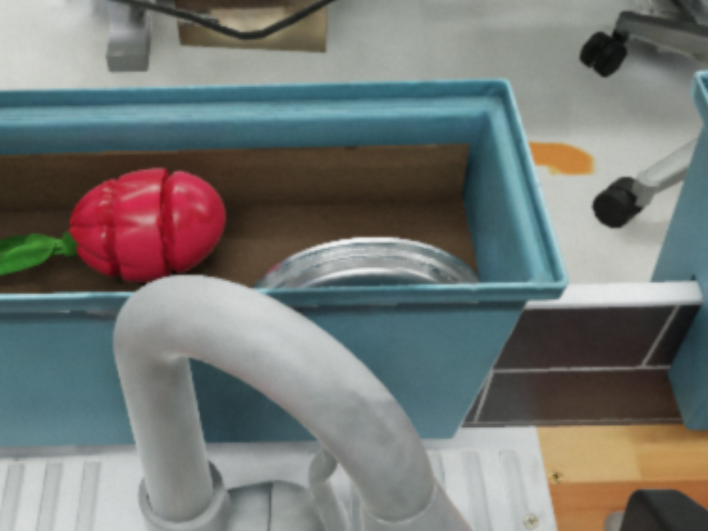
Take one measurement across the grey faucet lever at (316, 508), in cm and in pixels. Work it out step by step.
Physical size ≈ 2.9 cm
Endpoints: (271, 508), (344, 508)
Apparent size = 344 - 271 = 73 px
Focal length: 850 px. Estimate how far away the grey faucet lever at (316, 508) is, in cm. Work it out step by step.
Distance from the camera = focal length × physical size / apparent size = 850 × 2.9 / 73 = 33.8 cm
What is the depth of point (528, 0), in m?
1.604
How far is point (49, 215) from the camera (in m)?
0.342
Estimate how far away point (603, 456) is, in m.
0.407
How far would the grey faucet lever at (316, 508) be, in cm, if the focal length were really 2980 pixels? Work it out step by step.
Distance from the camera = focal length × physical size / apparent size = 2980 × 2.9 / 73 = 118.4 cm
